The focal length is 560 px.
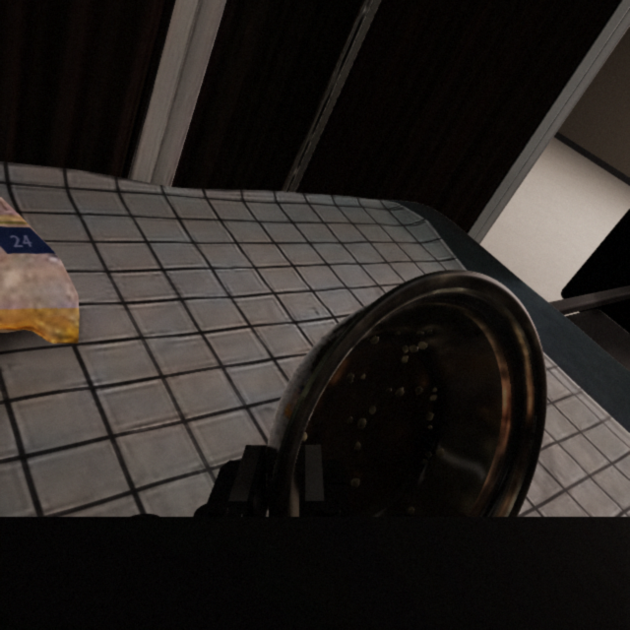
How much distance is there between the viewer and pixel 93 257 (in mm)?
444

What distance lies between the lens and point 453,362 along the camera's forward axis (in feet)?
0.751

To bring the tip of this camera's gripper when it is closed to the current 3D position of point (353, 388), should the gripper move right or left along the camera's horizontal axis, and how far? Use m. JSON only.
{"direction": "right", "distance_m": 0.025}

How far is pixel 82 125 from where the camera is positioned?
56.9 centimetres

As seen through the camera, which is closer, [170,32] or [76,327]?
[76,327]

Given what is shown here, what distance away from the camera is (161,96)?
0.590 meters

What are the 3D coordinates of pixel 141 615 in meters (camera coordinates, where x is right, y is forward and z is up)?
(-0.005, 0.017, -0.009)

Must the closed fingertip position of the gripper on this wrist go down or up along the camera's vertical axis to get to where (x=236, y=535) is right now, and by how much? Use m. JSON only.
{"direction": "up", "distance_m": 0.045}

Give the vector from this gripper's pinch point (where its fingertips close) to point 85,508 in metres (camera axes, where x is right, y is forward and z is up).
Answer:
(-0.109, 0.111, -0.047)

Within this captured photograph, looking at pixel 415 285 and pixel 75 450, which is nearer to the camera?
pixel 415 285

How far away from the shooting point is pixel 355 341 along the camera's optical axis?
16.1 centimetres

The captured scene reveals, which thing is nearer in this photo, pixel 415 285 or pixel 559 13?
pixel 415 285

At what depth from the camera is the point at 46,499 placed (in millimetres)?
283

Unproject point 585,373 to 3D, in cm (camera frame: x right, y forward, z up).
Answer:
(31.9, 65.5, -6.9)

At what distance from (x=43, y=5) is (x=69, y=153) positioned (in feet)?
0.470

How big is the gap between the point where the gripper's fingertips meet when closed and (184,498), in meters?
0.160

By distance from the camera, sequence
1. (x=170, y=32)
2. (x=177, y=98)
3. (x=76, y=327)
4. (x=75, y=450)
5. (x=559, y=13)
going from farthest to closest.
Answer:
(x=559, y=13) → (x=177, y=98) → (x=170, y=32) → (x=76, y=327) → (x=75, y=450)

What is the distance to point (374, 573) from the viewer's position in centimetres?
1.9

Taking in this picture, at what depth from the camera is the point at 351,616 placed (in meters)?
0.017

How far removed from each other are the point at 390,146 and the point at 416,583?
44.65 inches

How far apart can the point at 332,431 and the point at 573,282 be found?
154.0 centimetres

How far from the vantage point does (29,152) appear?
21.83 inches

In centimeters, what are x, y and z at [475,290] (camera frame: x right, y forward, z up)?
(5.5, 18.9, 0.8)

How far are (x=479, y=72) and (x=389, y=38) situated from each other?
19.7 cm

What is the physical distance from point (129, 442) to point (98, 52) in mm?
395

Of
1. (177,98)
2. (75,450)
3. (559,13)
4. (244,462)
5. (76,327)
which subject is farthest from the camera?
(559,13)
